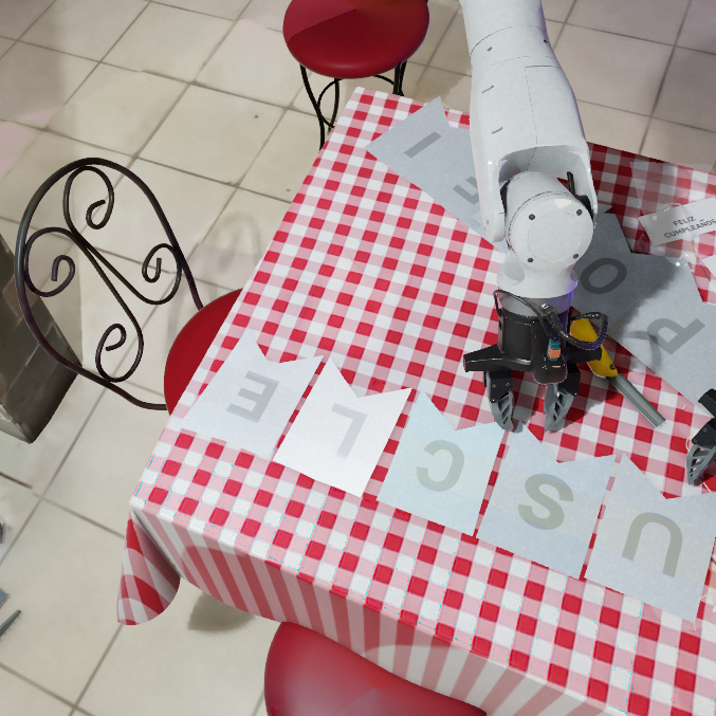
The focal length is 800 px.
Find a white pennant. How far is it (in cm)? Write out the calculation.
Position in the image: (348, 426)
Edges: (302, 405), (386, 445)
Span in pixels = √((386 - 302)² + (445 - 405)²) = 93 px
Actual span ≈ 11.6 cm
Depth = focal length × actual span / span in pixels = 800 × 11.6 / 93 = 99.8 cm
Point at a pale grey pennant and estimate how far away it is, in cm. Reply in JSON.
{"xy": [257, 403], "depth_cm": 101.1}
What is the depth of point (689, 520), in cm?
89.4
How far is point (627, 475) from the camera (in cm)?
92.6
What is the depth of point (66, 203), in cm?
121.3
